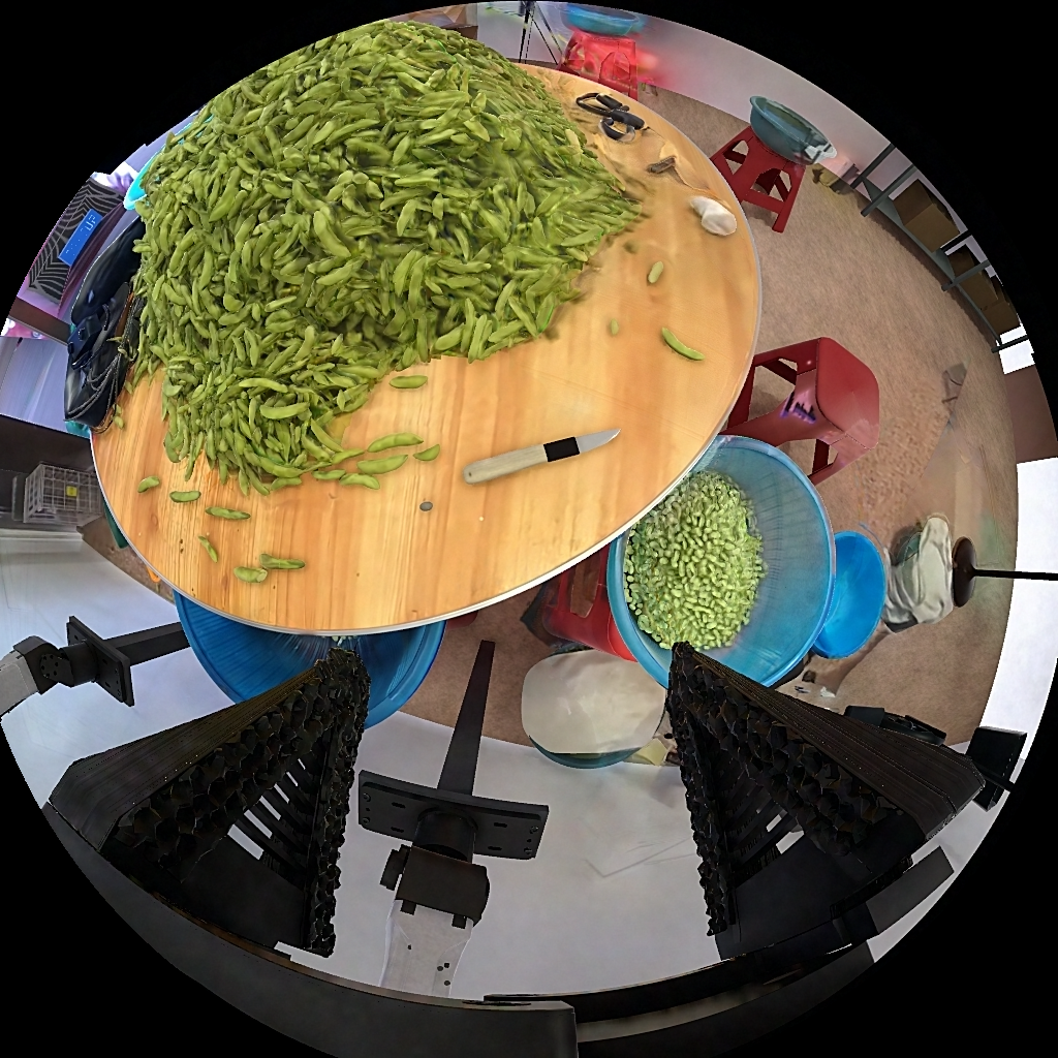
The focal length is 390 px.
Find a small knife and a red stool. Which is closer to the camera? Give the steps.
Small knife: at (537, 453), depth ≈ 35.6 cm
Red stool: at (840, 407), depth ≈ 68.8 cm
Depths: 35.6 < 68.8
Closer: small knife
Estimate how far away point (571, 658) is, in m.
0.948
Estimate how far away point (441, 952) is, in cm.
14.7
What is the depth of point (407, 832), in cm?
32.3
